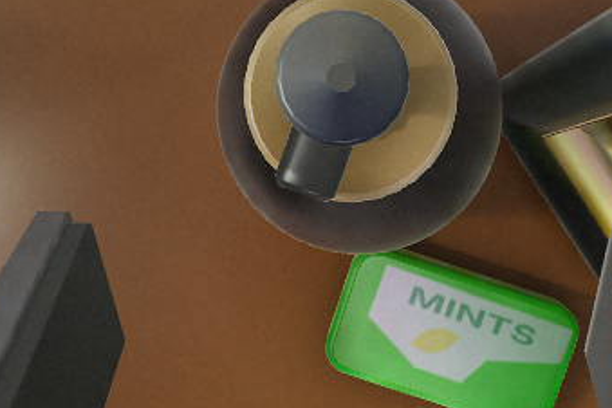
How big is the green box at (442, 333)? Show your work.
Actual span ≈ 8.7 cm
Edges: (339, 299), (564, 374)
Span in pixels = √((564 − 339)² + (374 − 299)²) = 237 px
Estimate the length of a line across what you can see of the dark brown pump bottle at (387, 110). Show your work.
Actual span ≈ 6.8 cm
Edges: (217, 110), (501, 110)
Span in pixels = 501 − 217 = 284 px
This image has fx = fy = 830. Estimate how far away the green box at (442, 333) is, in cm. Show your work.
Distance = focal length × actual span ÷ span in pixels = 830 × 8.7 ÷ 237 = 30.5 cm
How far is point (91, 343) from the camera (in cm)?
10.6
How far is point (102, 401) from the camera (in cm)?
11.0
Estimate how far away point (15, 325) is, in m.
0.091
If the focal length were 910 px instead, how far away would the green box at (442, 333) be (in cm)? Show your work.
Distance = focal length × actual span ÷ span in pixels = 910 × 8.7 ÷ 237 = 33.4 cm
